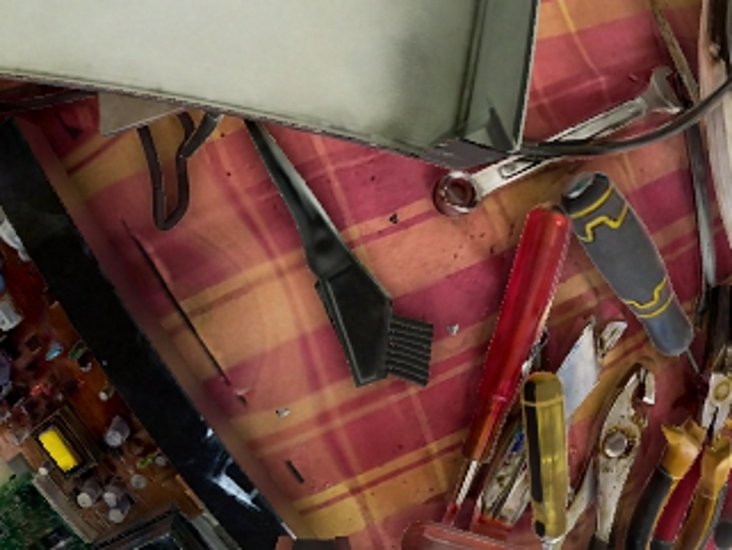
Which one is more distant from the lens: pixel x=290, y=516 or the slip joint pliers at x=610, y=468?
=> slip joint pliers at x=610, y=468
the red screwdriver at x=525, y=332 or pixel x=144, y=142 nearer to camera
=> pixel x=144, y=142
Could you check which is nearer to the camera, pixel x=293, y=190 or pixel x=222, y=90?
=> pixel x=222, y=90
How far from the camera would you say pixel x=163, y=197 is in meters?
=> 0.231
How far does pixel x=293, y=99 lie from the point of view of this shot in meters?
=> 0.133
